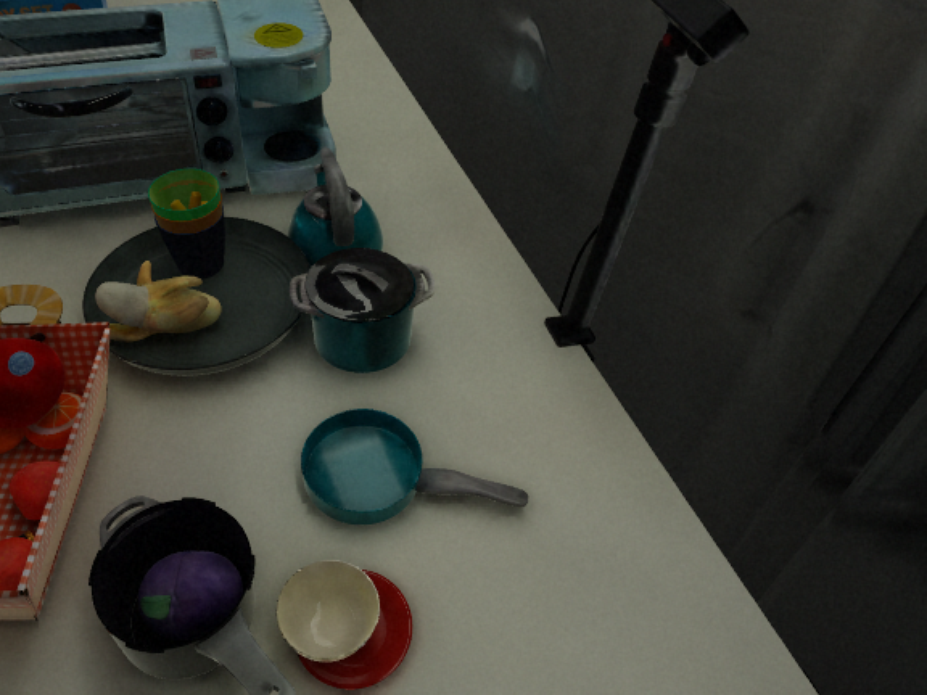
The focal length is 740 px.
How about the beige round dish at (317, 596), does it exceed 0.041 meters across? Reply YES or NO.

YES

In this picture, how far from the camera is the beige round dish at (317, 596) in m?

0.61 meters

